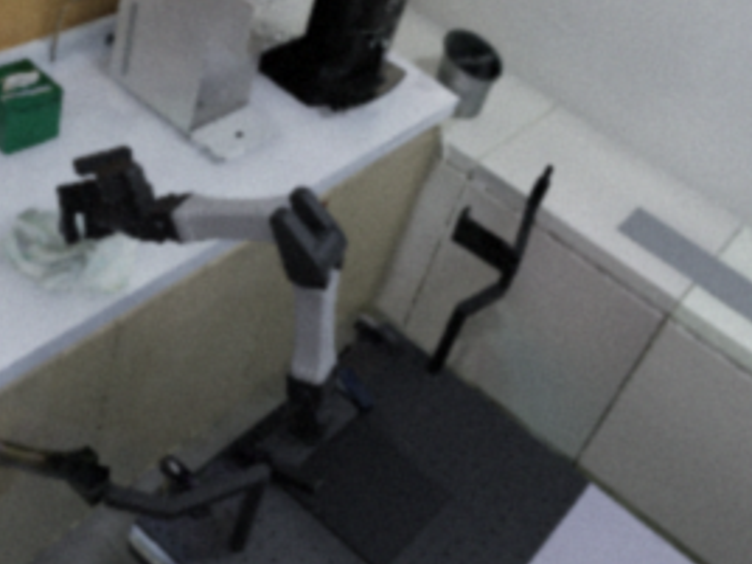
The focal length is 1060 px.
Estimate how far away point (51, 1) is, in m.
2.170
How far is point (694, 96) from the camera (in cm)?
273.1
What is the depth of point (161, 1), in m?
2.043
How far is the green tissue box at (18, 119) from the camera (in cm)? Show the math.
Physical size ≈ 16.8 cm
Edge pixels: (18, 62), (18, 151)
Size in the image = 151 − 62 = 89 px
Depth = focal length × physical size / size in the image = 1060 × 16.8 / 89 = 200.1 cm
